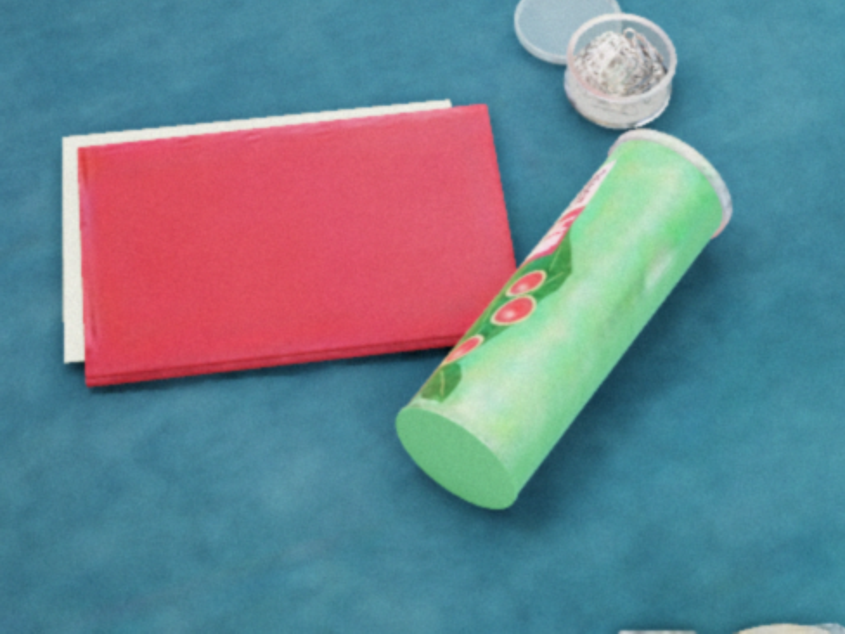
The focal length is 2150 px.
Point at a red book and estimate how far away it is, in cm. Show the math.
Pixel: (224, 222)
Edge pixels: (81, 267), (507, 220)
Apparent size = sqrt((507 - 81)**2 + (267 - 220)**2) = 429 px
True size ~ 22.2 cm
Depth = focal length * true size / apparent size = 2150 * 22.2 / 429 = 111.3 cm
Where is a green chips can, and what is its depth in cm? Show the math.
Pixel: (615, 226)
Edge pixels: (436, 481), (694, 166)
Apparent size = sqrt((694 - 436)**2 + (481 - 166)**2) = 407 px
True size ~ 20.4 cm
Depth = focal length * true size / apparent size = 2150 * 20.4 / 407 = 107.8 cm
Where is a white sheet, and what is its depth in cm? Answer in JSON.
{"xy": [77, 309], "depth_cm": 110.3}
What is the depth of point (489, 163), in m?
1.153
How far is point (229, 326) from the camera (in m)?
1.090
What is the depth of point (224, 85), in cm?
120.2
